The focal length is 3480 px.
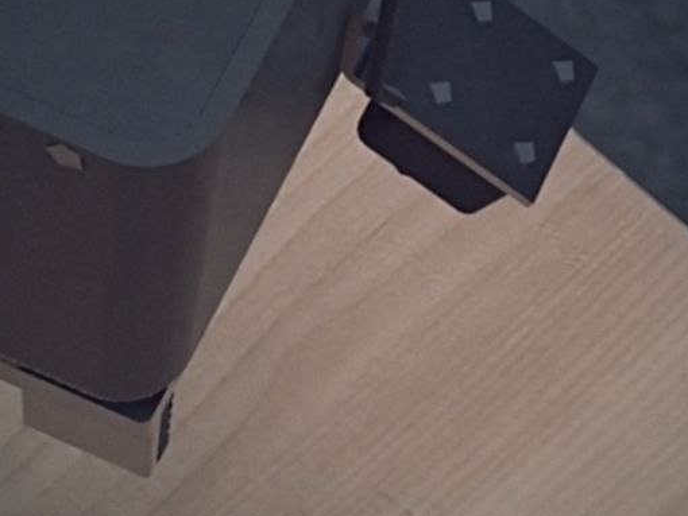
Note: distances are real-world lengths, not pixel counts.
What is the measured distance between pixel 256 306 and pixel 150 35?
0.402 m

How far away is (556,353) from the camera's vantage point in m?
0.840

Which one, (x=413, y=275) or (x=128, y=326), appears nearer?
(x=128, y=326)

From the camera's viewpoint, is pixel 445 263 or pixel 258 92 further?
pixel 445 263

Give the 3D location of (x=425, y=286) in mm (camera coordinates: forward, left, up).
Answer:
(847, -20, -7)

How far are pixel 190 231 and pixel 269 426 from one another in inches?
14.74

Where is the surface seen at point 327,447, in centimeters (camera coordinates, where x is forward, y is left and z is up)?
(82.6, 0.4, -4.5)

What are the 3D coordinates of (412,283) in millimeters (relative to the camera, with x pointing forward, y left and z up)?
(848, -17, -6)

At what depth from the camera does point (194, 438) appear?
32.54 inches

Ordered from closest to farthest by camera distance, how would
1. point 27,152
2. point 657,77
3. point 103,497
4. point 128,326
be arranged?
point 27,152
point 128,326
point 103,497
point 657,77

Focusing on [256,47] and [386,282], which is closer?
[256,47]

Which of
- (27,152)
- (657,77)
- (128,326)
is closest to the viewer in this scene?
(27,152)

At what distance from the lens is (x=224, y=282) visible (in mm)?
501

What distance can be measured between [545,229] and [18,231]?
0.403 m

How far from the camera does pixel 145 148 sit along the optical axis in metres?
0.436

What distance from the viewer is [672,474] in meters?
0.826

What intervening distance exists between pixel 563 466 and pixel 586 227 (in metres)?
0.065

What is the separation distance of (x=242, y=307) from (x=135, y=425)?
0.334m

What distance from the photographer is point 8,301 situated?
483 mm

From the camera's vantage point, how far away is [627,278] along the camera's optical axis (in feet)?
2.789

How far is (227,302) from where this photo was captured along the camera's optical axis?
844 millimetres

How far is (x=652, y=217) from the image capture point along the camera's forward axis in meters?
0.858

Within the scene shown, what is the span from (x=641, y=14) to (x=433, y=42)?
109.3 cm
